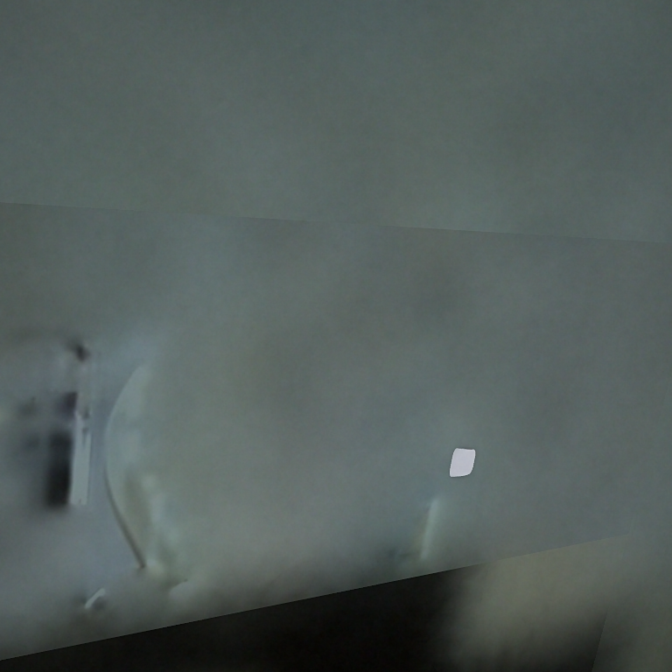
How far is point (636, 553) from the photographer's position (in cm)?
151.0

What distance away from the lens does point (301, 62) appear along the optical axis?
0.905 meters

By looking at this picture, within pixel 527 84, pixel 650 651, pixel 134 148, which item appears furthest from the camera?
pixel 650 651

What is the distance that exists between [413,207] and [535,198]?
198mm

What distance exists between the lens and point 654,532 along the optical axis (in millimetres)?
1517

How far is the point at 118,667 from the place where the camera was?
3.381 ft

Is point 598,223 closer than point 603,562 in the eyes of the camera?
Yes

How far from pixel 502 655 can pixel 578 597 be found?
0.573 ft

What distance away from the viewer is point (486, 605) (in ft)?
4.411

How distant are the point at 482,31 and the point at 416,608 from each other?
2.699 ft

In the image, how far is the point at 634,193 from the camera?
1221 mm

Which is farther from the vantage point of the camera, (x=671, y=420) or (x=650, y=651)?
(x=650, y=651)

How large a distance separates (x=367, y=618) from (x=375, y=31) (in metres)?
0.803

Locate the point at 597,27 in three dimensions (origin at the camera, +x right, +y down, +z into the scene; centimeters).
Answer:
(34.0, -40.2, 109.1)

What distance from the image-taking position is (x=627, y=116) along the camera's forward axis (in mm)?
1167

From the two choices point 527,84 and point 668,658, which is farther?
point 668,658

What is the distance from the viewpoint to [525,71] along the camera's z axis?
105.6 cm

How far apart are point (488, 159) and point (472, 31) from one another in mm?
158

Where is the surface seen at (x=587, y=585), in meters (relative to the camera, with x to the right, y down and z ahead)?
(0.440, 0.437, 1.466)

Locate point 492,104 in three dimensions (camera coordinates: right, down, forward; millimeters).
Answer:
(195, -289, 1046)

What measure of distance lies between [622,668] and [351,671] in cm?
66.0

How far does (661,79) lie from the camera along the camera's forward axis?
1.177m

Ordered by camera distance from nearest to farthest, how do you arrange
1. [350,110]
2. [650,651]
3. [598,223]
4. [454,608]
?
[350,110], [598,223], [454,608], [650,651]
